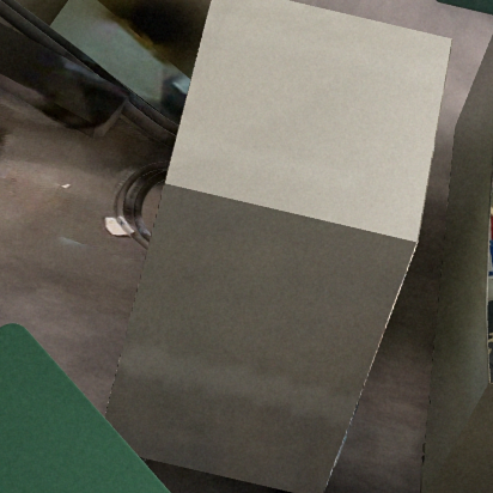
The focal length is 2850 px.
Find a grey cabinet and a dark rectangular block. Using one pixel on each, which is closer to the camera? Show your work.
Grey cabinet: at (227, 393), depth ≈ 358.8 cm
Dark rectangular block: at (43, 86), depth ≈ 415.2 cm
Depths: 358.8 < 415.2
Closer: grey cabinet
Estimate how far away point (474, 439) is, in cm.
363.8
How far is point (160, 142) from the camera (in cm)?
416.2
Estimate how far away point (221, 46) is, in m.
3.455
